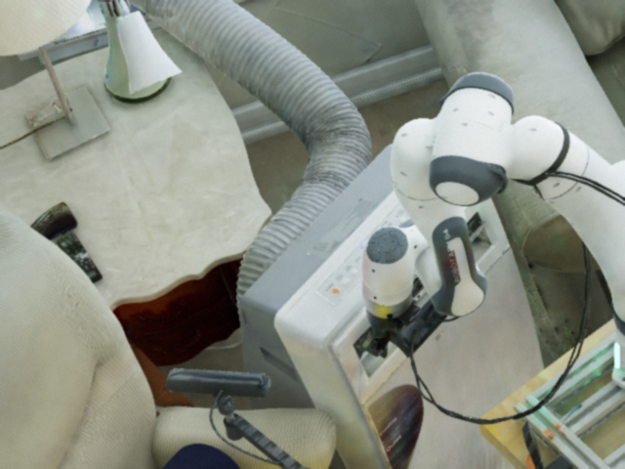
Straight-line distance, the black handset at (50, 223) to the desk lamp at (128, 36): 1.3ft.
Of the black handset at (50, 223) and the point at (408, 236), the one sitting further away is the black handset at (50, 223).
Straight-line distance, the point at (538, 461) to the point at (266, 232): 2.9ft.
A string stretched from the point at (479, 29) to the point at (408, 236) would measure 3.0ft.
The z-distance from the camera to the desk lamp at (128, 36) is 16.0ft.
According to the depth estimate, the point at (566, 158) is 12.5ft from the camera.
